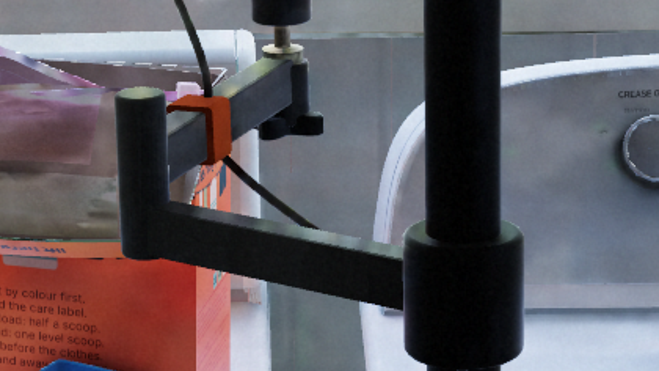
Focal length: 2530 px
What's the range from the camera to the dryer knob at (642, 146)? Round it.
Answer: ~186 centimeters
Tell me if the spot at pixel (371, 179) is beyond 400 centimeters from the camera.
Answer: No
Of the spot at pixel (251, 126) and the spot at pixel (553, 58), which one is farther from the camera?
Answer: The spot at pixel (553, 58)
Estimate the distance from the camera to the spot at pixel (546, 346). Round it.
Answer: ~181 centimeters
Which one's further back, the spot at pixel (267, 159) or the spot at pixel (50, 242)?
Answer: The spot at pixel (267, 159)
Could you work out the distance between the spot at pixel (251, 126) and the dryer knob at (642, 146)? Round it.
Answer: ~74 centimeters
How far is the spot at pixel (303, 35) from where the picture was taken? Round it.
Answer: ~210 centimeters
